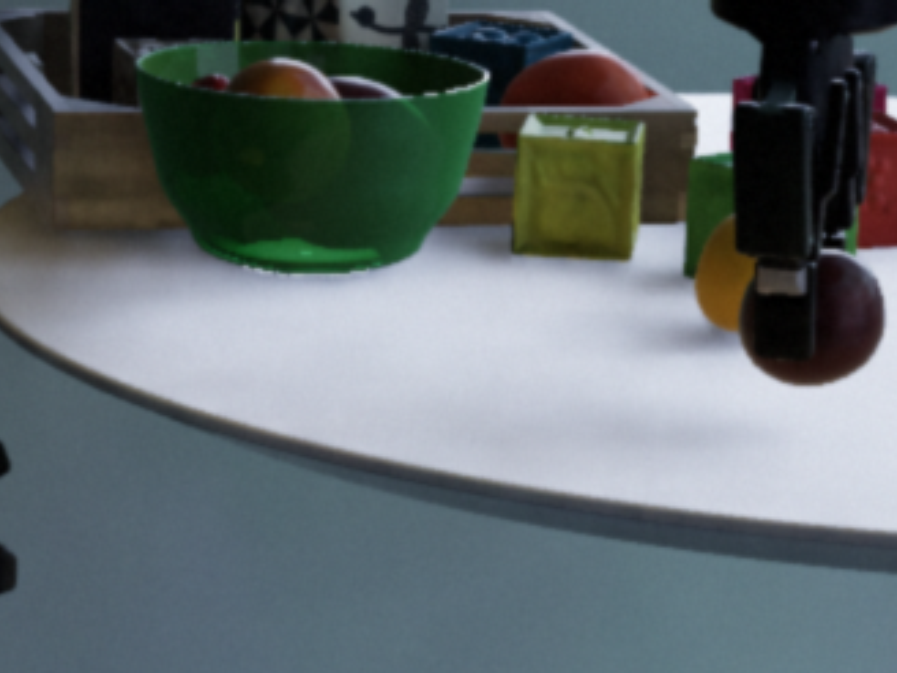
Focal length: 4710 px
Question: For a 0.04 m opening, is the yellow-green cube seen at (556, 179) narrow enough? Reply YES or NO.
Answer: NO

